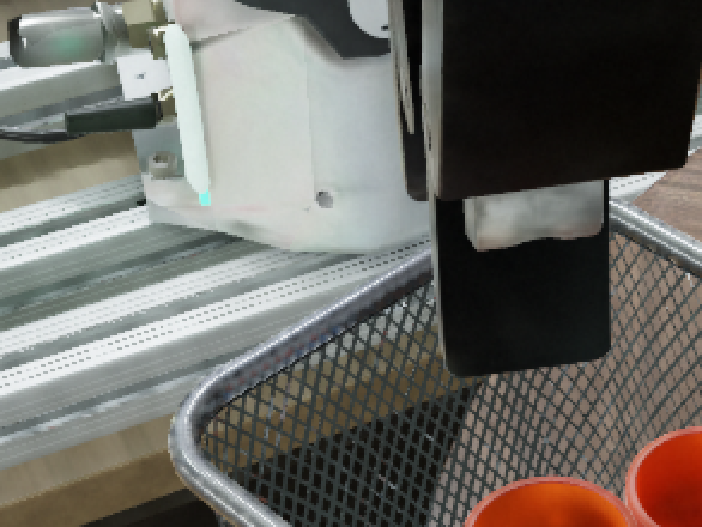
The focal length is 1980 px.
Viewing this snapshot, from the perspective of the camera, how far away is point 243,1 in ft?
2.489

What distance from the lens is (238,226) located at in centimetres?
81.8

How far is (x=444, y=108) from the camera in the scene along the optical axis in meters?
0.193

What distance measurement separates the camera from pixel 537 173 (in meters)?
0.205

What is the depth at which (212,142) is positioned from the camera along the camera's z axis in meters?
0.804

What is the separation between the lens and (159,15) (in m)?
0.853

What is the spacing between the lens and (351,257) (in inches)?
32.35

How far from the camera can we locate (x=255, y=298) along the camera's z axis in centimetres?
79.3

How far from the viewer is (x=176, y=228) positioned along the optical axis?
839 millimetres
